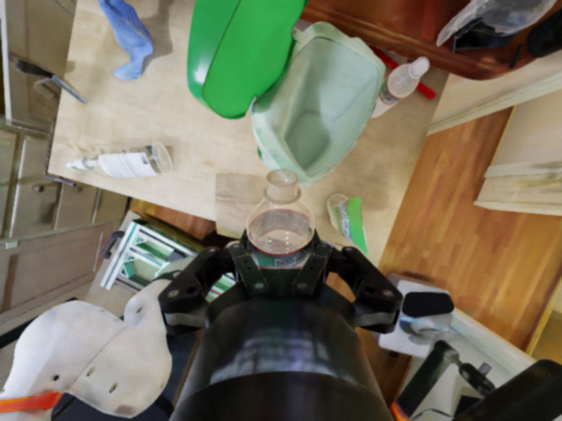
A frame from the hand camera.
What's the camera's distance to the clear pump bottle at pixel <118, 160>? I need it in centimeters. No need to be exact.
49 centimetres
Out of the pale green bin at pixel <312, 89> and the kitchen drawer at pixel <28, 196>, which is closer in?
the pale green bin
Measure how far the clear pump bottle at pixel <118, 160> and the pale green bin at pixel <312, 89> are from each other. I need it in centimeters. No need to be exact.
52 centimetres
which is nearer, pixel <494, 68> or pixel <330, 42>
pixel <330, 42>
Estimate the distance from the camera to pixel <39, 408>. I need it in centimeters. No need to be exact.
27 centimetres
